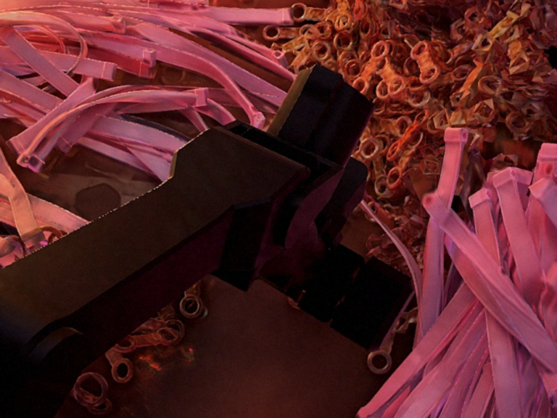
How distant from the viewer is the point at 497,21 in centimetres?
66.2

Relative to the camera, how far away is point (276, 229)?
1.345 ft

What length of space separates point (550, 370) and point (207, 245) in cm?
28.0

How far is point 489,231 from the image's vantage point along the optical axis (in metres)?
0.59

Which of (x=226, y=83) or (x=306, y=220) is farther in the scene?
(x=226, y=83)

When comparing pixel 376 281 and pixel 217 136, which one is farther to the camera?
pixel 376 281

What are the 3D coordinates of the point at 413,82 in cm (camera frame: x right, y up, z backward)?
(12.3, 11.5, -69.5)

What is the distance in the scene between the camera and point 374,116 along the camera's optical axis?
731 mm

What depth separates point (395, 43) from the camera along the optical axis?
0.73m

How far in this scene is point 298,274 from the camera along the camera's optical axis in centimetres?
53.3

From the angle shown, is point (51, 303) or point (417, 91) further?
point (417, 91)

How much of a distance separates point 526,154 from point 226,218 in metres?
0.40

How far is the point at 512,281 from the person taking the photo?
22.52 inches

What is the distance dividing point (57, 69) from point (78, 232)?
0.49m

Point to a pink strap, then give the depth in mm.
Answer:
(57, 22), 763 mm

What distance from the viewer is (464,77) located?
2.190 feet

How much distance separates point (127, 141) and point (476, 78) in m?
0.33

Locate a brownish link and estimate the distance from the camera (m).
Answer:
[384,352], 0.648 m

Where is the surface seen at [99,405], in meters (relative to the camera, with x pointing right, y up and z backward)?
(-0.147, -0.161, -0.628)
